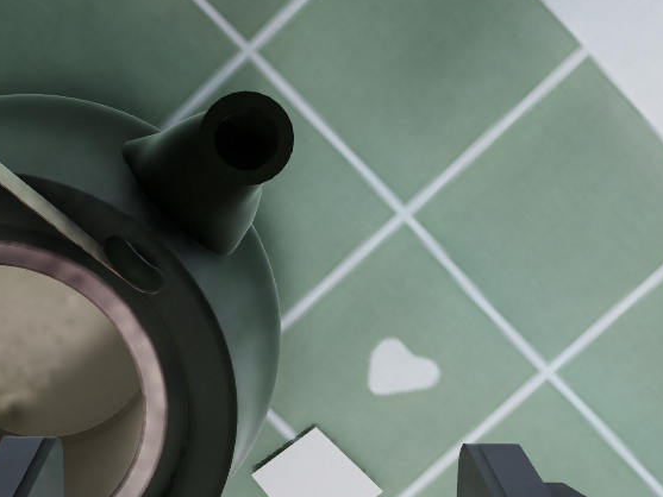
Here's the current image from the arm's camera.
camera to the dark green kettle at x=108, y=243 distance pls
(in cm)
18.6 centimeters.

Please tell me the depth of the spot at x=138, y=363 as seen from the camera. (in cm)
19.7 centimeters.

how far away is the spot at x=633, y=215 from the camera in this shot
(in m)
0.261 meters.

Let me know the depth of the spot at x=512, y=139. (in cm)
25.6 centimeters.

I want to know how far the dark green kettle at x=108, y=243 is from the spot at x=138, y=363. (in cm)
2.2 centimeters.

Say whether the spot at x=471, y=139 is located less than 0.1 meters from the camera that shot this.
No.

